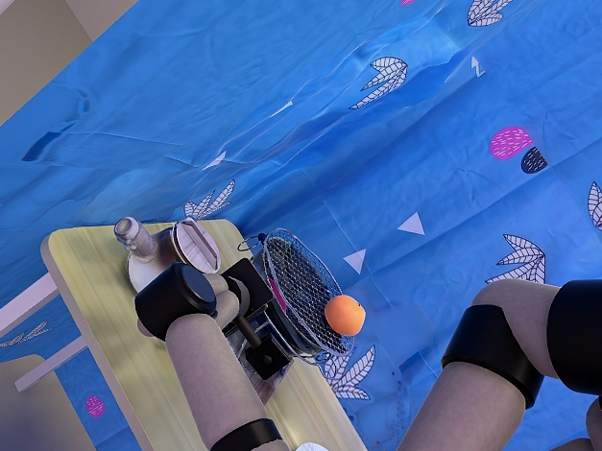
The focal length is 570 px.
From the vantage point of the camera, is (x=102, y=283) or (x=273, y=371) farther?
(x=102, y=283)

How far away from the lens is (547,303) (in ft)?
1.612

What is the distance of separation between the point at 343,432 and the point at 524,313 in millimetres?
817

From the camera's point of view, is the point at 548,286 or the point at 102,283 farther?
the point at 102,283

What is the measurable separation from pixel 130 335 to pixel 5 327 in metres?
0.215

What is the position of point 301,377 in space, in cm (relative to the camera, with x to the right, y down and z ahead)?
(0.0, 31.9, 120.5)

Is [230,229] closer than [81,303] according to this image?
No

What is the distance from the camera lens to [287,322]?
36.85 inches

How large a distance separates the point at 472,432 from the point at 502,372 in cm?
5.7

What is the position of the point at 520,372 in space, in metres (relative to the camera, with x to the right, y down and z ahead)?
(0.189, 0.127, 0.493)

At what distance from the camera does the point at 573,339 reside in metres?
0.450

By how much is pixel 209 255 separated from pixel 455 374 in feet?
1.596

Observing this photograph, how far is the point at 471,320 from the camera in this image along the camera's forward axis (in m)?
0.533

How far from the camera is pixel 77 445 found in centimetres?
156.6

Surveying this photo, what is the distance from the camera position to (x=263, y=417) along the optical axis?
19.92 inches

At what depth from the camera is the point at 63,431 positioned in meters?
1.556

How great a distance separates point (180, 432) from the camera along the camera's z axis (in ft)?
2.650
